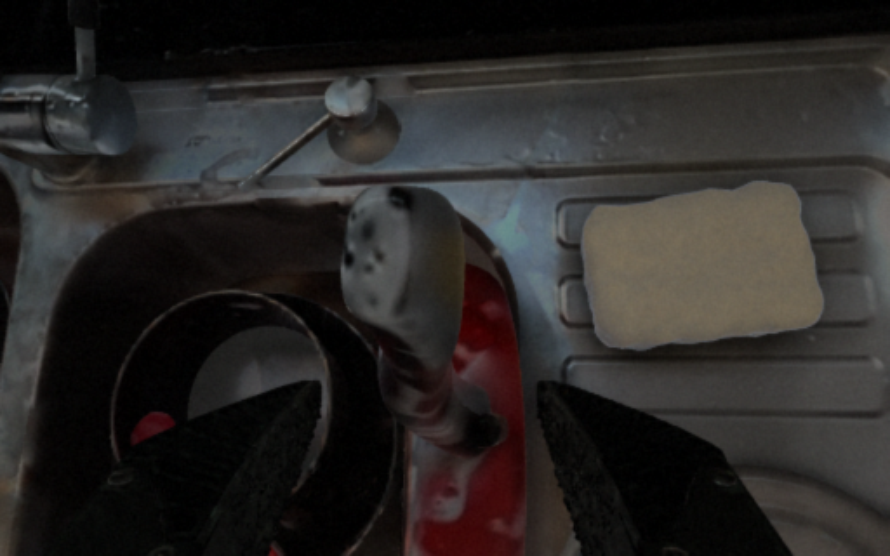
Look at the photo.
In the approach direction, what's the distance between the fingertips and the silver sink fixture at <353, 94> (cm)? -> 18.0 centimetres.
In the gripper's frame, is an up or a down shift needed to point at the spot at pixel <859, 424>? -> Down.
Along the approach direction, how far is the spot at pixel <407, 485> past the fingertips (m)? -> 0.045 metres.
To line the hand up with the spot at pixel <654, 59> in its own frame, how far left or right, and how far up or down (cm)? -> 12.4 centimetres right; 9.3 centimetres up.
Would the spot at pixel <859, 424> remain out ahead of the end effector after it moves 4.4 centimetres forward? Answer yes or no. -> Yes.
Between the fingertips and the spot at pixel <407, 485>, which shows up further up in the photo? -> The fingertips.
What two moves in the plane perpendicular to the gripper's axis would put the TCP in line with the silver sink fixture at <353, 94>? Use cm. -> 4.5 centimetres left; 7.5 centimetres up.
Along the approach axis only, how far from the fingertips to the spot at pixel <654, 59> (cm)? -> 20.4 centimetres.
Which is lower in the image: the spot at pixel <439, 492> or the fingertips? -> The spot at pixel <439, 492>.
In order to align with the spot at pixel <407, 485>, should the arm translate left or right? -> Left.
